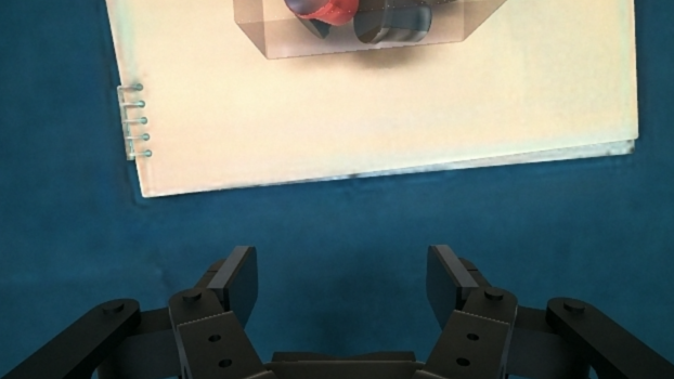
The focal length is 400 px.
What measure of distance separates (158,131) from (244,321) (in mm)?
147

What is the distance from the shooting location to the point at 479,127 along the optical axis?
0.751 feet

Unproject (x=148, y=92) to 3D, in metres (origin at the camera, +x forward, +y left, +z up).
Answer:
(0.231, 0.109, 0.056)

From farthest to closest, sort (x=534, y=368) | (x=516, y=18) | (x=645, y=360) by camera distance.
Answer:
(x=516, y=18) > (x=534, y=368) > (x=645, y=360)

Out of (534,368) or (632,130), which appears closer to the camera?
(534,368)

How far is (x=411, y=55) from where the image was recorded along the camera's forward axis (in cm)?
22.6

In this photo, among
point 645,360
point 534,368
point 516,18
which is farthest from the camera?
point 516,18

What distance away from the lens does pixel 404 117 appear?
22.9 centimetres

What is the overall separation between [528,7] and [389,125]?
101 mm

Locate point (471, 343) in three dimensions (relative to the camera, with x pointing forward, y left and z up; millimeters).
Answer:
(79, -27, -31)

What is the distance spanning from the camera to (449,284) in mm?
123

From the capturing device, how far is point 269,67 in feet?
0.749

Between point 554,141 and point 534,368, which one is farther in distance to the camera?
point 554,141

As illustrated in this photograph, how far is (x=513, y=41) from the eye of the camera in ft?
0.735

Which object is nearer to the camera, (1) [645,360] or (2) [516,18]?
(1) [645,360]

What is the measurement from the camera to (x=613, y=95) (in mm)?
226

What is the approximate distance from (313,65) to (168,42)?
8.4 cm

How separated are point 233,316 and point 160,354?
3.0cm

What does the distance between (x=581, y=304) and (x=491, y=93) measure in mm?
155

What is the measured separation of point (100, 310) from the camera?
0.102 meters

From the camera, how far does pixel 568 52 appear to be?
0.734ft

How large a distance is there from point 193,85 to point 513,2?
187mm

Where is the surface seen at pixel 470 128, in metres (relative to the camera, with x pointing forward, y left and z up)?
(0.229, -0.077, 0.035)
